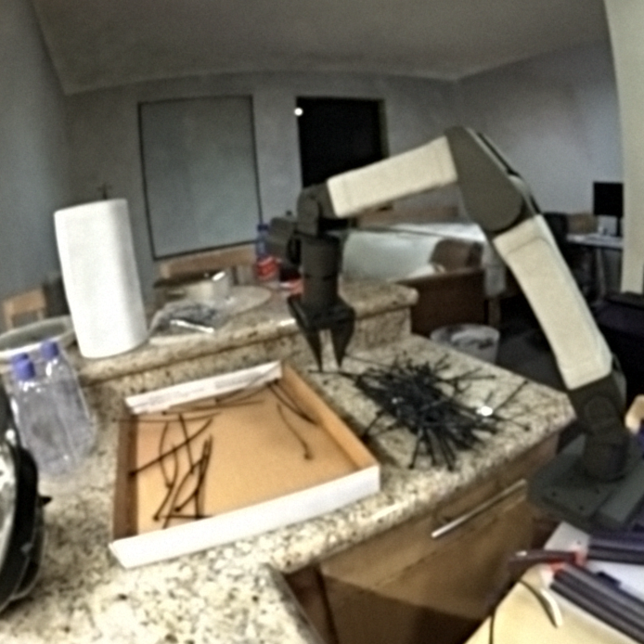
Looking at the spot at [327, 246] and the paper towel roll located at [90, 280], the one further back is the paper towel roll located at [90, 280].
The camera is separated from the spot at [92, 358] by 30in.
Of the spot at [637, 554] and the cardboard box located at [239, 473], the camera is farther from the cardboard box located at [239, 473].
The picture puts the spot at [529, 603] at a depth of 14in.
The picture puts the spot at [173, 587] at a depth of 15in.
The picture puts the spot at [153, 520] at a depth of 19in.
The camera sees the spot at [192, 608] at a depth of 14in.
